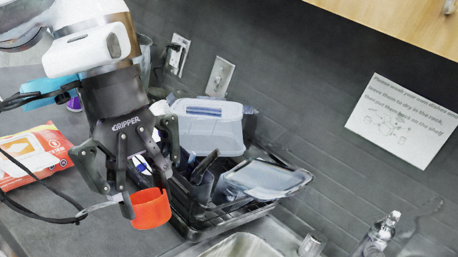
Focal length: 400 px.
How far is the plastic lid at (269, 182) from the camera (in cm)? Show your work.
Physical size ≈ 16.1 cm
Edges: (227, 172), (300, 190)
Size in pixels = √((300 - 227)² + (190 - 172)²) = 75 px
Depth = focal length × physical size / size in pixels = 400 × 16.1 / 75 = 85.9 cm
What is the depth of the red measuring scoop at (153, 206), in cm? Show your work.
Physical size ≈ 4.4 cm
Edges: (134, 212), (169, 203)
Size in pixels = √((169 - 134)² + (212 - 203)²) = 36 px
Depth = focal length × physical size / size in pixels = 400 × 4.4 / 36 = 48.9 cm
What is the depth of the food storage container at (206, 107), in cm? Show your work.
Physical size ≈ 20.0 cm
Edges: (168, 103), (253, 112)
Size in pixels = √((253 - 168)² + (112 - 103)²) = 85 px
Depth = focal length × physical size / size in pixels = 400 × 20.0 / 85 = 94.1 cm
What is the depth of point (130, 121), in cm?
45.8
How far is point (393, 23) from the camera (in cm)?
51.1
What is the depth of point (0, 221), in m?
0.78
